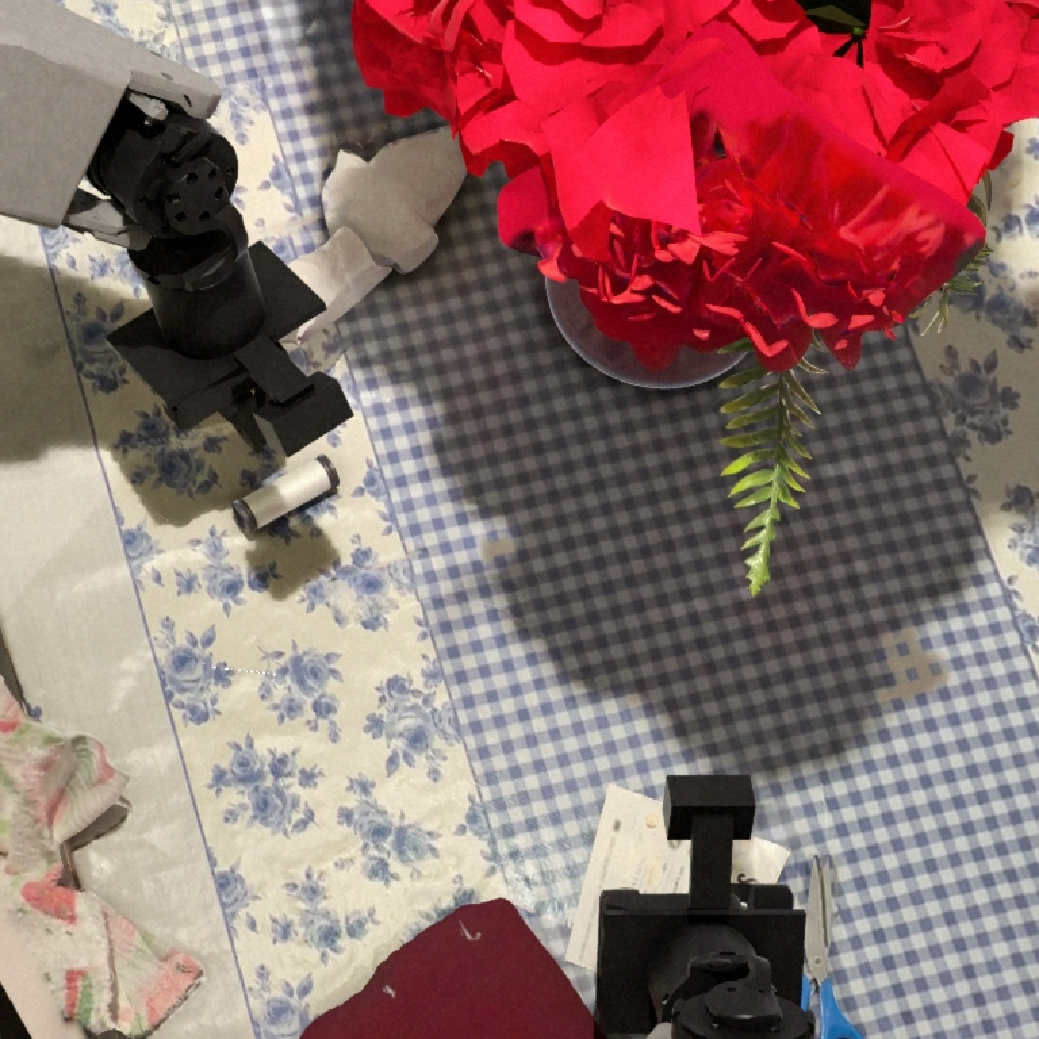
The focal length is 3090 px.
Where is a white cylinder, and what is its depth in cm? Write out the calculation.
Position in the image: (319, 475)
Edges: (238, 520), (334, 467)
Apparent span = √((334 - 238)² + (520 - 467)²) = 110 px
Physical span ≈ 6.1 cm
Distance from the camera = focal length × physical span / apparent span = 3090 × 6.1 / 110 = 171.4 cm
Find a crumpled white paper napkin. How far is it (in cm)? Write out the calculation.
Position in the image: (398, 202)
Edges: (323, 212), (426, 258)
Apparent span = √((426 - 323)² + (258 - 212)²) = 113 px
Physical span ≈ 6.7 cm
Distance from the camera = focal length × physical span / apparent span = 3090 × 6.7 / 113 = 183.2 cm
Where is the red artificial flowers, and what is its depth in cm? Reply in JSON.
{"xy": [842, 129], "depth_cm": 141.6}
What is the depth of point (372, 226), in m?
1.787
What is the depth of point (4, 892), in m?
1.650
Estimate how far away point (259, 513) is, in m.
1.722
